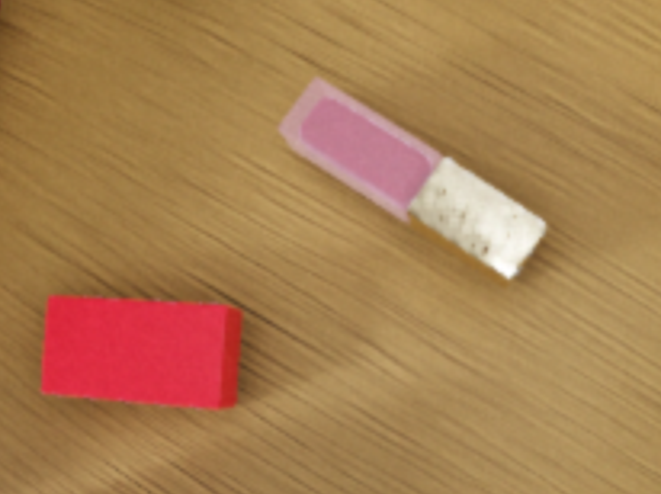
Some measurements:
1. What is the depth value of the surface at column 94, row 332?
9.3 in
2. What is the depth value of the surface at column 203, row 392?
9.0 in
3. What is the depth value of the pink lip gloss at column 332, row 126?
9.1 in
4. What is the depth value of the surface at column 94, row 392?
9.2 in
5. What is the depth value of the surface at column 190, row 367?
9.0 in
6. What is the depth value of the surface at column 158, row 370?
9.1 in
